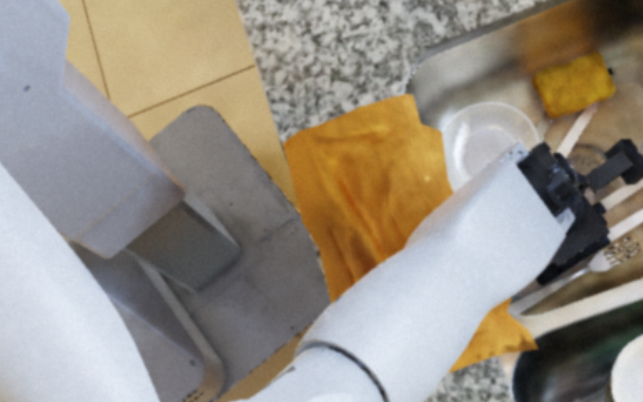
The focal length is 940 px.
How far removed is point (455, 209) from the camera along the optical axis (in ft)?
2.64

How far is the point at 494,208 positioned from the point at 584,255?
0.33 m

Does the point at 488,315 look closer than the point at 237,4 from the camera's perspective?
Yes

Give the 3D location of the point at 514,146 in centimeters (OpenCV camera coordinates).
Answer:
(18.2, -5.1, 89.8)

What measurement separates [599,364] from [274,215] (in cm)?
81.0

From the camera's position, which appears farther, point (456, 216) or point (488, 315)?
point (488, 315)

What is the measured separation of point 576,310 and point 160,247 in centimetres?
76.0

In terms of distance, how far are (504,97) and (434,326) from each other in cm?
53.6

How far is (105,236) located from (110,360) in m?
0.77

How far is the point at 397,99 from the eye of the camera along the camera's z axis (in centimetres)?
104.8

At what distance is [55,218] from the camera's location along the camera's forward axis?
1213 mm

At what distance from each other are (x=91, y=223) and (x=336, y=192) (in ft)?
1.34

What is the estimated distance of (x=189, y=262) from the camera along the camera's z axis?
162.1cm

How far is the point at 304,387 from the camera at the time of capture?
0.64 meters

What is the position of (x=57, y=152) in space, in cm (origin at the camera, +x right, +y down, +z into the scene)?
(-31.0, -5.6, 111.3)

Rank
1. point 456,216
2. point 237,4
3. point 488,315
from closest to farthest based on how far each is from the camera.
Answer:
point 456,216 → point 488,315 → point 237,4

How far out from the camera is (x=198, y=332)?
1.68 m

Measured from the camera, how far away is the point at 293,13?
111.8 centimetres

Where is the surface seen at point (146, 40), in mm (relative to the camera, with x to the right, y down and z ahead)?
(-404, -368, 2214)

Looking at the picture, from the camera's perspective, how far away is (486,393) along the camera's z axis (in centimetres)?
93.1

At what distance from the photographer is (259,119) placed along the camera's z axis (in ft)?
6.84

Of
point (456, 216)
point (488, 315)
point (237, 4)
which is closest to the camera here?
point (456, 216)

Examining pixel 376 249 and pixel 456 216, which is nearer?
pixel 456 216
